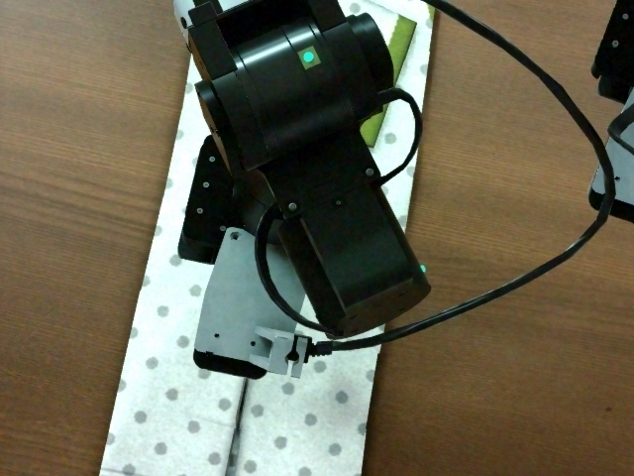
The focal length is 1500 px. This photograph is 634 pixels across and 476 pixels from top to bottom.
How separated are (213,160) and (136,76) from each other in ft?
0.805

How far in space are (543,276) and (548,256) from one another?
0.014 metres

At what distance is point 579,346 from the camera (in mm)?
1013

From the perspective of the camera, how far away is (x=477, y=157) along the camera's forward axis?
1.044 meters

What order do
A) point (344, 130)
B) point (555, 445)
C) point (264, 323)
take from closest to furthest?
1. point (344, 130)
2. point (264, 323)
3. point (555, 445)

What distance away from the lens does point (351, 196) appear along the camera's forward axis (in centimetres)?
70.2

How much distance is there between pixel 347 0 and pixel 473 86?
4.24 inches

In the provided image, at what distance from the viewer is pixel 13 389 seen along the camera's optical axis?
1009mm

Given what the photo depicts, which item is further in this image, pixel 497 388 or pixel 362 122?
pixel 497 388

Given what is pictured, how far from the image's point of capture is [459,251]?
1029 mm

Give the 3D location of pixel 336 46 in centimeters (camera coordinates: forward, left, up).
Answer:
(66.1, -0.9, 8.5)

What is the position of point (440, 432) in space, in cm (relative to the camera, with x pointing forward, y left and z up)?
(100.0, -8.2, -13.0)

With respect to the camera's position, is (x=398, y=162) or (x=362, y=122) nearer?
(x=362, y=122)

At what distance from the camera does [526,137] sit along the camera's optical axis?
1.047 metres

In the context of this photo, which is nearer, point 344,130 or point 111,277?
point 344,130

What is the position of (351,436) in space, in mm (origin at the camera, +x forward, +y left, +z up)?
(990, -23, -132)

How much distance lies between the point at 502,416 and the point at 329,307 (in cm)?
32.4

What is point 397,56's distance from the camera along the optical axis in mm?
1047

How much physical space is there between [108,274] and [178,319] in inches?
2.41

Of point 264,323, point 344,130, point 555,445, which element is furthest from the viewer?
point 555,445

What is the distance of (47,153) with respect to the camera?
104.7cm

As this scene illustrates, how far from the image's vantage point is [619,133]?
0.724 metres

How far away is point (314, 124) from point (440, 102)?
39.6 cm
